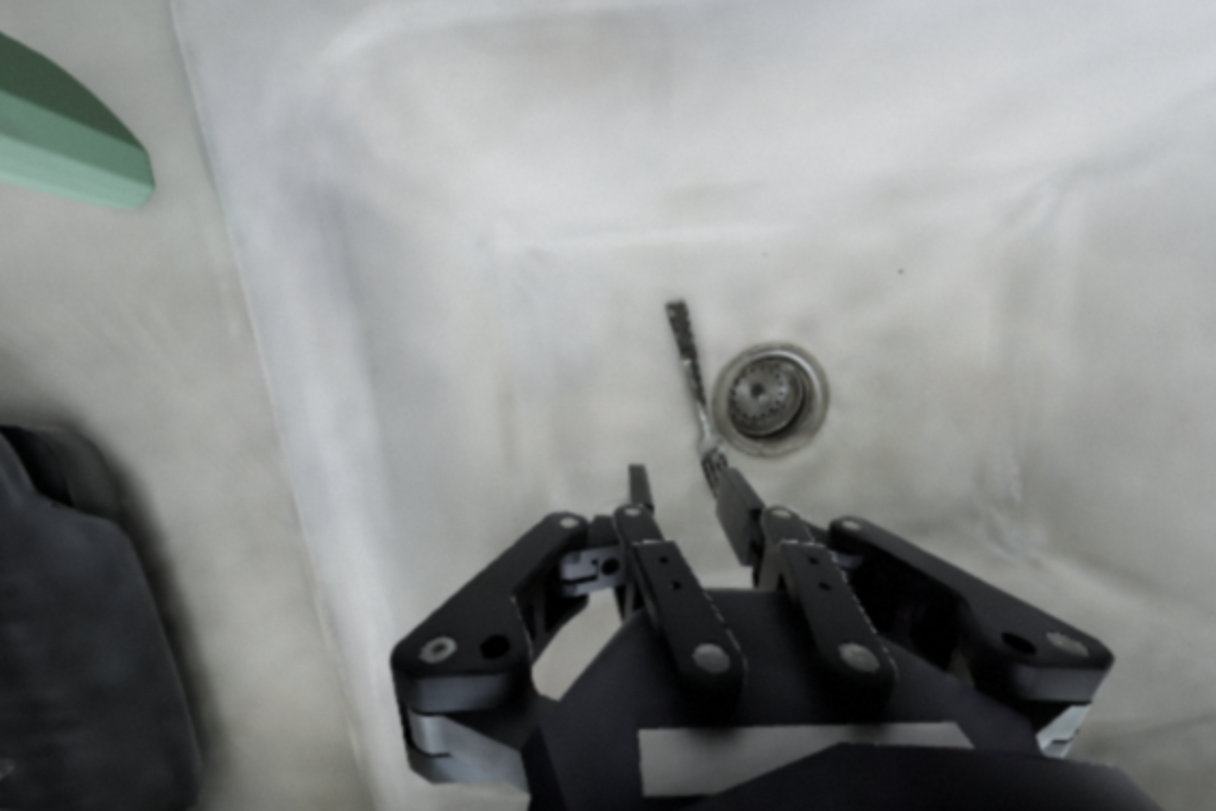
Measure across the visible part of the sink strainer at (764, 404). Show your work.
True span ≈ 7.7 cm
Opposite edges: (764, 360), (764, 433)
Span in the image = 433 − 360 = 73 px
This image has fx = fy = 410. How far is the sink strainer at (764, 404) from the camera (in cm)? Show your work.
Depth = focal length × true span ÷ span in the image = 410 × 7.7 ÷ 73 = 43.2 cm
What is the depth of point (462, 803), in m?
0.248
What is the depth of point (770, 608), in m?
0.091
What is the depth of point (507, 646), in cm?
7.6
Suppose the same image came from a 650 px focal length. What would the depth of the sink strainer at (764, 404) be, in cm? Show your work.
Depth = focal length × true span ÷ span in the image = 650 × 7.7 ÷ 73 = 68.6 cm
